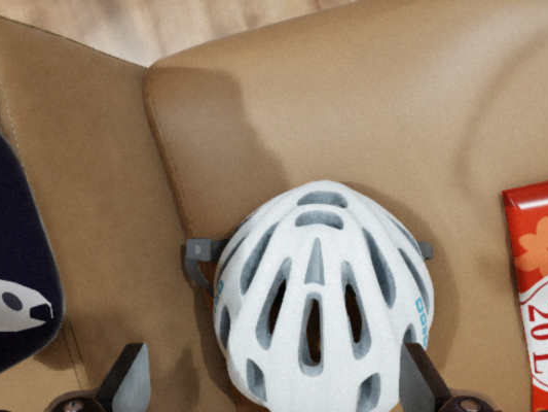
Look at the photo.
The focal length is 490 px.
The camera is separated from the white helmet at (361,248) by 39.5 centimetres.
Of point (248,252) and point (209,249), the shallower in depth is point (248,252).
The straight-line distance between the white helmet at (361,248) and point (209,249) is 17.5 centimetres.
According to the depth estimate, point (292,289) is 39.7 centimetres from the camera.
